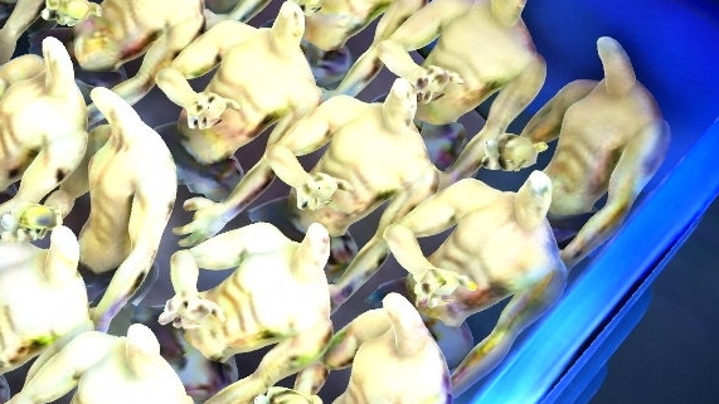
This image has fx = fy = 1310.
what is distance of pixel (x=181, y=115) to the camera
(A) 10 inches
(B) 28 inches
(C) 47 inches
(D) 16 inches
B
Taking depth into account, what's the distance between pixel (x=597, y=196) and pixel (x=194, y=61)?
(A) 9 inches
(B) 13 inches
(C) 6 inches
A
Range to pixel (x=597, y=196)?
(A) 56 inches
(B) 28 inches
B
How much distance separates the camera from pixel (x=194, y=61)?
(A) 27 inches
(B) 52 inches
A
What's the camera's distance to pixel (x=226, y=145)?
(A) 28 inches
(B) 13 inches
A
